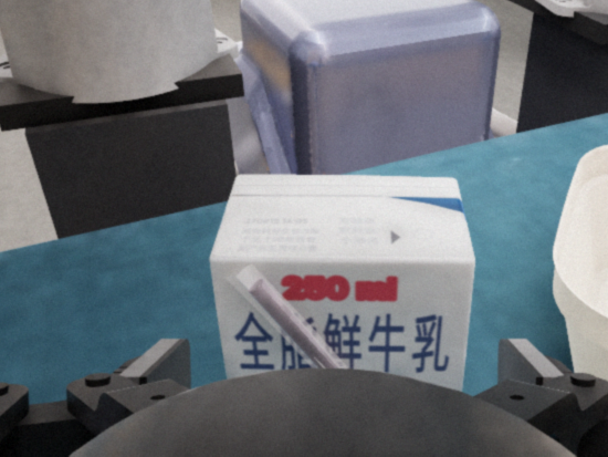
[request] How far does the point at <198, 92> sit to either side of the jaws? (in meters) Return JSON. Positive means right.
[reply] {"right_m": -0.114}
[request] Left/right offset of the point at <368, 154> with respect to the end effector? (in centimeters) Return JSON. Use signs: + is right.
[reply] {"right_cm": 1.6}
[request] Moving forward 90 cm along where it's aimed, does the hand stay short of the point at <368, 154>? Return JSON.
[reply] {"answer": false}
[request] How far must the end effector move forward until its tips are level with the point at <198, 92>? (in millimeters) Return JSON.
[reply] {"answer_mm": 305}
